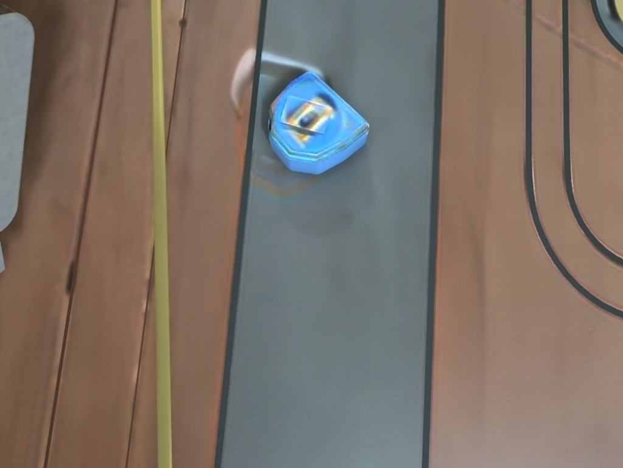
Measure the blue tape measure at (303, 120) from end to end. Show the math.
Actual span ≈ 6.3 cm
Endpoints: (278, 96), (343, 160)
Span in pixels = sqrt((343 - 278)^2 + (160 - 96)^2) = 91 px
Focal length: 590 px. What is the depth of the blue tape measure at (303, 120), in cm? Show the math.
Depth = focal length * actual span / span in pixels = 590 * 6.3 / 91 = 40.8 cm
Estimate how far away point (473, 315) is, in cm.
39.8
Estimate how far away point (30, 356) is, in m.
0.399
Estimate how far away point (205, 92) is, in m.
0.434
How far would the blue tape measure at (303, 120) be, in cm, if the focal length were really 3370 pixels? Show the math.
Depth = focal length * actual span / span in pixels = 3370 * 6.3 / 91 = 233.3 cm
